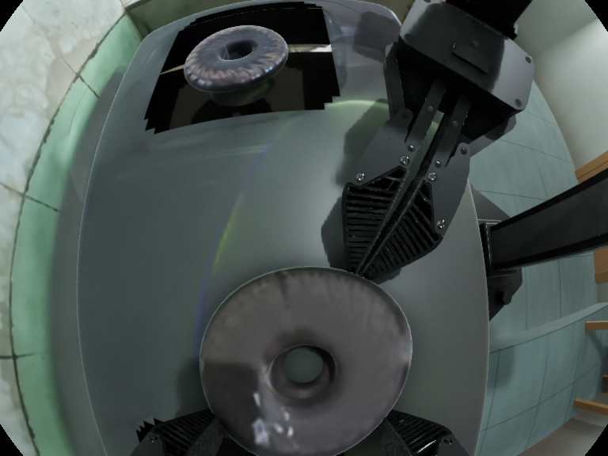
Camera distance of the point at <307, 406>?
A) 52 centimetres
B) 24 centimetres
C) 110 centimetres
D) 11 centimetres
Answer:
D) 11 centimetres
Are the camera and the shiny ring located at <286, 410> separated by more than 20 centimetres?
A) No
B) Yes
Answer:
A) No
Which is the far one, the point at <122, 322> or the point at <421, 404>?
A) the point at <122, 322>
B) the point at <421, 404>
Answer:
A) the point at <122, 322>
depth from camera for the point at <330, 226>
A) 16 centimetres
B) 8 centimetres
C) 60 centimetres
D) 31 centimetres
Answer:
A) 16 centimetres
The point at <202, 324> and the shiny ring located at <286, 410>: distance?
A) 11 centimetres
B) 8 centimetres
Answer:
B) 8 centimetres
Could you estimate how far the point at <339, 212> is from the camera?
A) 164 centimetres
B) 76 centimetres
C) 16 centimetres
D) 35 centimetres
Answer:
C) 16 centimetres
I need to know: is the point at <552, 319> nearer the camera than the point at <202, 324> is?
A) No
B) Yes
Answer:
A) No
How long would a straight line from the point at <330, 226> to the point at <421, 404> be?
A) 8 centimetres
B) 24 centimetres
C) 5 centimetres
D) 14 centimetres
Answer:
D) 14 centimetres
